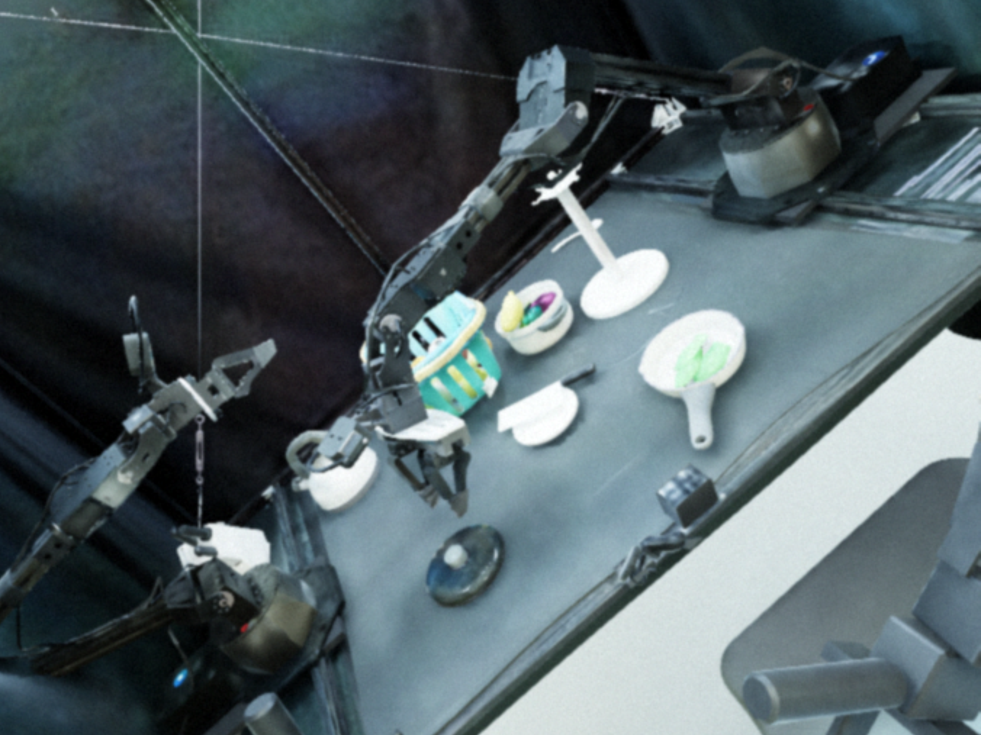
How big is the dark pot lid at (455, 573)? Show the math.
Physical size ~ 11.2 cm
Edges: (431, 598), (498, 532)
Apparent size = sqrt((498 - 431)**2 + (598 - 532)**2) = 94 px
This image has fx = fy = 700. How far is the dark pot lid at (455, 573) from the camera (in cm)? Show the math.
Depth = focal length * physical size / apparent size = 700 * 11.2 / 94 = 83.4 cm
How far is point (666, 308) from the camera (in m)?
0.949
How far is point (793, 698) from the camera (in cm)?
32.6
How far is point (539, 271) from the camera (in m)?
1.277
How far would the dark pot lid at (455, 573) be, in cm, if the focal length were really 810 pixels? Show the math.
Depth = focal length * physical size / apparent size = 810 * 11.2 / 94 = 96.5 cm
